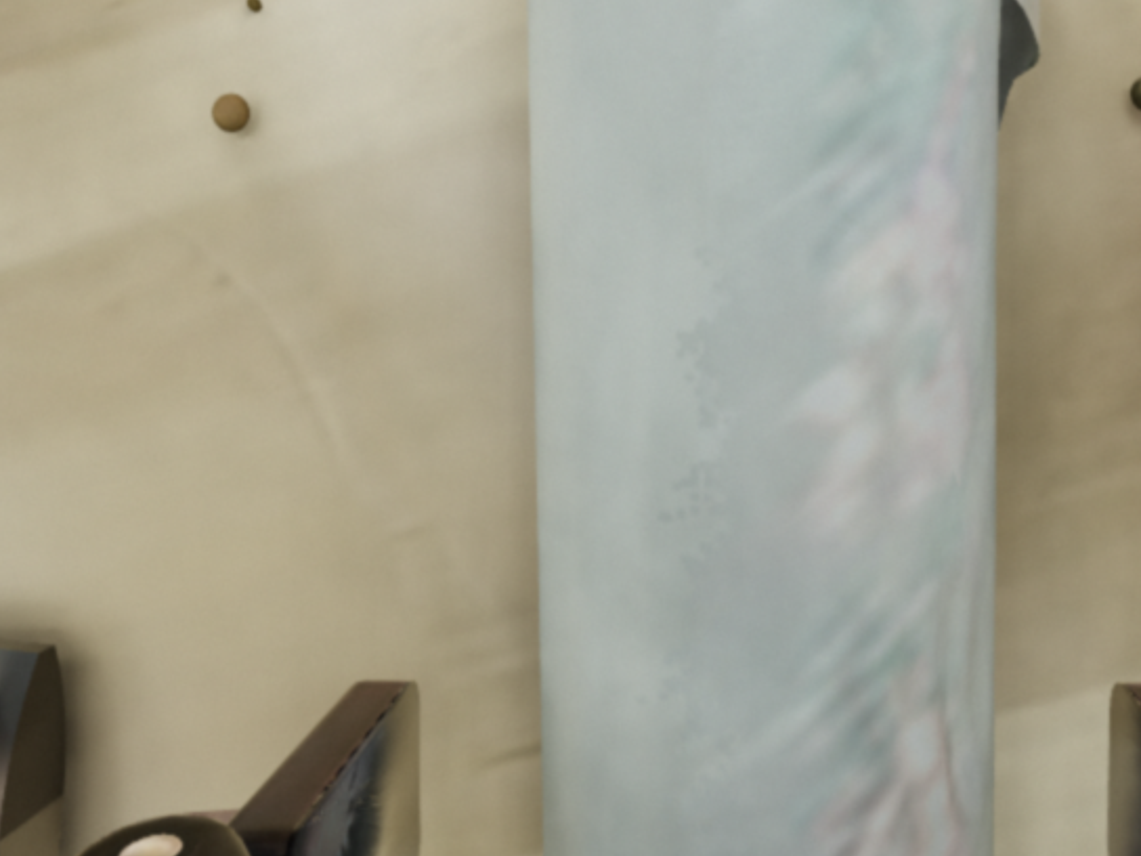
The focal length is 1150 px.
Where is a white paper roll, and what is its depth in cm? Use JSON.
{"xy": [816, 682], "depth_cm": 11.4}
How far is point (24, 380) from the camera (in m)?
0.169
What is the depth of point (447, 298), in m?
0.167
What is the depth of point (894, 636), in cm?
11.6
